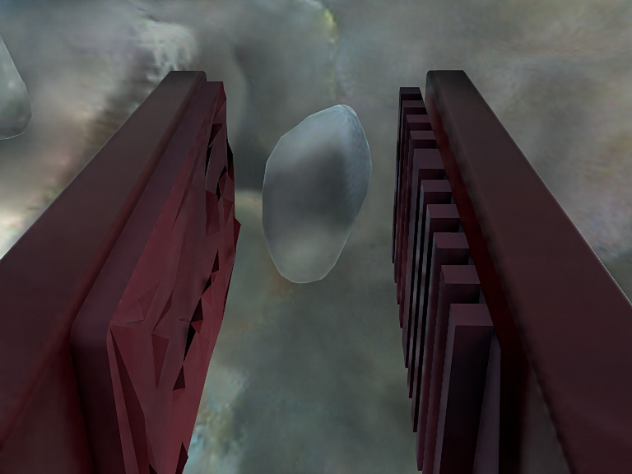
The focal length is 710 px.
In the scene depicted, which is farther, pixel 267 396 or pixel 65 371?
pixel 267 396

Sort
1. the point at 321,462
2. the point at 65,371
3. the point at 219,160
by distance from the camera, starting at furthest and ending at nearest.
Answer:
the point at 321,462 → the point at 219,160 → the point at 65,371

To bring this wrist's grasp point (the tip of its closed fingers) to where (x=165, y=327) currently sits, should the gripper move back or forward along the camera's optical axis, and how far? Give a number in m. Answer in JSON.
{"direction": "back", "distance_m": 0.031}

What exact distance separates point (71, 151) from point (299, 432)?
48mm

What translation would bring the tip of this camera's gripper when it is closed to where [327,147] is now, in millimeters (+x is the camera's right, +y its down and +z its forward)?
(1, -2, -3)

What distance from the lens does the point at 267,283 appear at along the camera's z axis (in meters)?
0.100

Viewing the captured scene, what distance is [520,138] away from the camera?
8.2 cm

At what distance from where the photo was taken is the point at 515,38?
7.0 cm

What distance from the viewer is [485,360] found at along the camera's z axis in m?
0.039

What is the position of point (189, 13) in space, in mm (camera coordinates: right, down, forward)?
(-14, -25, 80)

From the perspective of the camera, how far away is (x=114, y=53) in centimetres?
8.3

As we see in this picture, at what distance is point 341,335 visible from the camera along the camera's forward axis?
9.7 cm

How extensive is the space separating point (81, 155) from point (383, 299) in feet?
0.143

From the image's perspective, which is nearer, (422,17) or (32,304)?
(32,304)

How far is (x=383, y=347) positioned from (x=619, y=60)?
0.154 ft

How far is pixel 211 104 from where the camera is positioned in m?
0.067

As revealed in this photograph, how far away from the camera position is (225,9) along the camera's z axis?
0.080 m

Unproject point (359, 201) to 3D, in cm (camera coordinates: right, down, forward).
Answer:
(0.5, -0.4, 8.0)

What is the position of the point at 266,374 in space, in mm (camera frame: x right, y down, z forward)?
(-7, 20, 101)

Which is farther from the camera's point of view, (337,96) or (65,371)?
(337,96)

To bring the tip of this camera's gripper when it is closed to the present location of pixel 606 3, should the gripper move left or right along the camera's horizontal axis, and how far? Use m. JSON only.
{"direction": "right", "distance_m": 0.026}

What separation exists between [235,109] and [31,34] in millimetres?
25

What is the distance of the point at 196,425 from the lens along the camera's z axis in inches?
3.86

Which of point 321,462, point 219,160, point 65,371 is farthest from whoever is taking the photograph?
point 321,462

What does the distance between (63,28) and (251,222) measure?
36 mm

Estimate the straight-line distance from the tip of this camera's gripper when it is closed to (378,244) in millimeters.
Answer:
17
